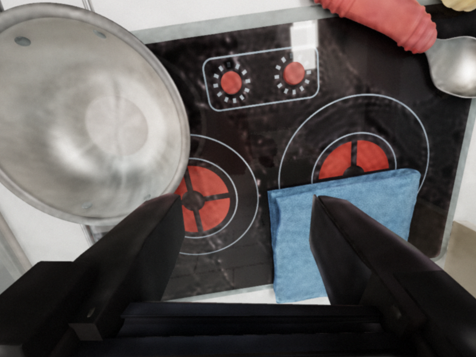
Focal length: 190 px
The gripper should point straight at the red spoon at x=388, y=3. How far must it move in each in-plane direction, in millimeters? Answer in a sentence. Lining up the fingers on the red spoon at x=388, y=3 means moving them 70 millimetres to the right and 86 millimetres up.
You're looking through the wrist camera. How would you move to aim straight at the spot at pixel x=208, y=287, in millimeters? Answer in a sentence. The alignment correction needed for the spot at pixel x=208, y=287 in the gripper frame is 31 millimetres to the left and 103 millimetres down.
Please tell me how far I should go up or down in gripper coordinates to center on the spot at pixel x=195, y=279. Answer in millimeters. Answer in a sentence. The up/down move of the end effector in its own frame that lines it up with the spot at pixel x=195, y=279 is 94 millimetres down.
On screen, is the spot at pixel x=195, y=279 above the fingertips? No.
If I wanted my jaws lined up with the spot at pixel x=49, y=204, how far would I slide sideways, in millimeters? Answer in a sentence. The left-right offset of the spot at pixel x=49, y=204 with respect to the end effector is 101 millimetres to the left.
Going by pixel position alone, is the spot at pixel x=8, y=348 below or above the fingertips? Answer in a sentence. In the photo, the spot at pixel x=8, y=348 is below the fingertips.
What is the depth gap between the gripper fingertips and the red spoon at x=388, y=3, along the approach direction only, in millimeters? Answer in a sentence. Projected onto the approach axis, the distance from the fingertips to the red spoon at x=388, y=3 comes to 51 millimetres.
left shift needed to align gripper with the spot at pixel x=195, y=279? Yes
